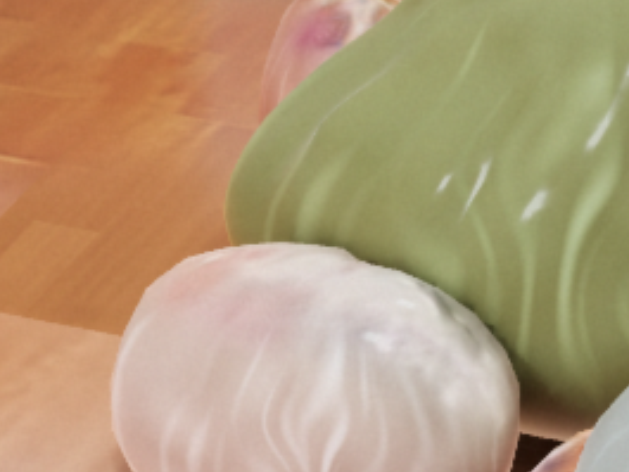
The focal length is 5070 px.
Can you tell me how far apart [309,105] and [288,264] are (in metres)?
0.190

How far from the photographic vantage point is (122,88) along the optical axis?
492.2 centimetres

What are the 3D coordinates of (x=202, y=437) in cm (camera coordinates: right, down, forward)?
(-9.0, 16.3, 408.1)

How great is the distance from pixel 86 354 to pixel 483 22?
51.4 cm

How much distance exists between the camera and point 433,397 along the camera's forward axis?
4.029 metres

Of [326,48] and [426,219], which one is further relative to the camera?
[326,48]

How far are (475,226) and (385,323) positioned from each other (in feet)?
0.373

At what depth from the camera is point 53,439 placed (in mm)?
4271

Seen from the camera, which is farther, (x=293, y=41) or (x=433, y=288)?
(x=293, y=41)

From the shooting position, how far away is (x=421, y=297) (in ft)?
13.316

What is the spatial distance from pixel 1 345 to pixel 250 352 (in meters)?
0.425

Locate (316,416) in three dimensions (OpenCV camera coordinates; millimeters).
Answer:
(2, 144, 4038)

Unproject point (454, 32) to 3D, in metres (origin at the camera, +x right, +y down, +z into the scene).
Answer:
(0.115, -0.167, 4.158)

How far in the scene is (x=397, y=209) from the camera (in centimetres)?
409.1

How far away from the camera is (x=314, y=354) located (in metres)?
4.037

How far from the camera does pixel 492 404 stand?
4.045 metres

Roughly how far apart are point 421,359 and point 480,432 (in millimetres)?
76

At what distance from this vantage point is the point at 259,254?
4115 mm

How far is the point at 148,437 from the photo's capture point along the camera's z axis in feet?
13.502

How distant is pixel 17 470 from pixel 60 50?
34.07 inches
